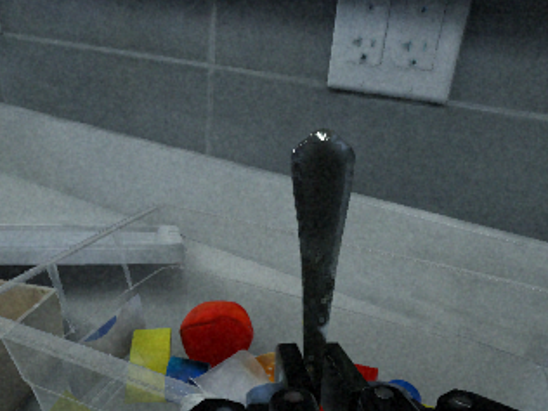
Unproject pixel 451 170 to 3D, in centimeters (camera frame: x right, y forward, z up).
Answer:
(16.0, 46.2, 2.4)

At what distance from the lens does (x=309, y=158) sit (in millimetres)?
148

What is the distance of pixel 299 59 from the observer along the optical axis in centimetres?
51.5

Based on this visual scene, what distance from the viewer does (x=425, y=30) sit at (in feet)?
1.456

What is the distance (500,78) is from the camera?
0.428 m

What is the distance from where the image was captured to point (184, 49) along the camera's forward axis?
1.912 ft

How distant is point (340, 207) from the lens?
149 millimetres

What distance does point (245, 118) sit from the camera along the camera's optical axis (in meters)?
0.563

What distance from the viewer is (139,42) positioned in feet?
2.014

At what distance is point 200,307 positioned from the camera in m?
0.384
